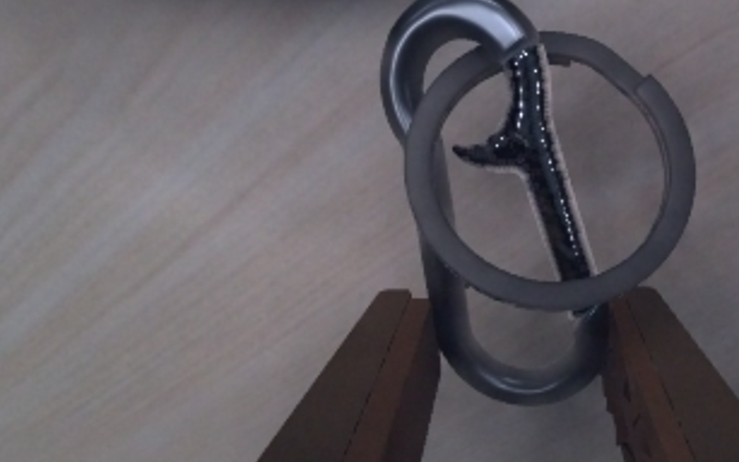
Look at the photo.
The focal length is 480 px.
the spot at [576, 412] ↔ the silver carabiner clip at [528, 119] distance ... 80 mm
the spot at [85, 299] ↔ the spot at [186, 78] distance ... 58 mm
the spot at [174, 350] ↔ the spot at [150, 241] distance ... 26 mm
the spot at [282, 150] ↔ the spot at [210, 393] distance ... 63 mm
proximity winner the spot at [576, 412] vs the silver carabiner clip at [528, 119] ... the silver carabiner clip at [528, 119]
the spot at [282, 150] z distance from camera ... 109 mm
